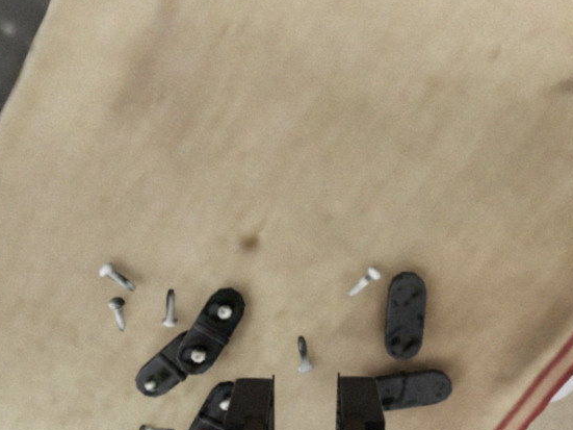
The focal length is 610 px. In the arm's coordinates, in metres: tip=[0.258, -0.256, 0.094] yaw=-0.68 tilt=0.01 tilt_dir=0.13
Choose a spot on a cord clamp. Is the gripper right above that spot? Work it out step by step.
Cord clamp: at (395, 386)
Going straight down, the gripper lands at: (306, 362)
Offset right in the picture ≈ 0.024 m
Offset up in the picture ≈ -0.006 m
Picture right, in the arm's axes = (cos(yaw), sin(yaw)) = (cos(-0.68), sin(-0.68)) = (0.778, -0.629)
Picture up, in the arm's axes = (-sin(yaw), cos(yaw)) = (0.629, 0.778)
Move = offset right × picture right + offset up × picture up = 0.024 × (0.778, -0.629) + (-0.006) × (0.629, 0.778) = (0.015, -0.020) m
New position = tip + move = (0.258, -0.256) + (0.015, -0.020) = (0.273, -0.276) m
Length of the move = √(0.015² + (-0.020)²) = 0.025 m
Lined up (within 0.02 m)? 0.025 ≥ 0.02, so no
